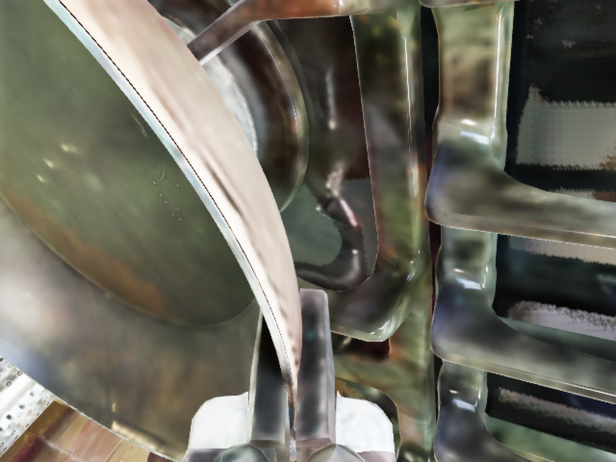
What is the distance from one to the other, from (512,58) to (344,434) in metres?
0.11

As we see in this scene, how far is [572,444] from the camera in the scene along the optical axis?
205 millimetres

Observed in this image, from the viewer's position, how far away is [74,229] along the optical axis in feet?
0.62

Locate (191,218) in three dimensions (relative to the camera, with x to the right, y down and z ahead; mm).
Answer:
(-35, -4, 148)

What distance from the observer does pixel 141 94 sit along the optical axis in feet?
0.22

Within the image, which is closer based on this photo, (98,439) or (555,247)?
(555,247)

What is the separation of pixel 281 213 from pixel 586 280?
0.406 feet

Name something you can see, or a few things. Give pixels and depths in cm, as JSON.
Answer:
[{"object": "stove grate", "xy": [494, 209], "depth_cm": 11.2}]

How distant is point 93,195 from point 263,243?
10.6 cm

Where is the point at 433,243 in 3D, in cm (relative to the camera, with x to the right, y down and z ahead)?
(5.0, 0.5, 19.5)

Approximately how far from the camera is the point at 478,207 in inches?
4.45

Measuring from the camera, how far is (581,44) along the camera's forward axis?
0.13m

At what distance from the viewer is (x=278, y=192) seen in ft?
0.67

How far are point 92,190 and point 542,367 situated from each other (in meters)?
0.15

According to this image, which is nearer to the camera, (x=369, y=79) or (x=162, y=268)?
(x=369, y=79)

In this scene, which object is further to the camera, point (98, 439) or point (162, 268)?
point (98, 439)

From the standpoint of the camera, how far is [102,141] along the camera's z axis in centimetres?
14.6

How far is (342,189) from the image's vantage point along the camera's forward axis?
19.9cm
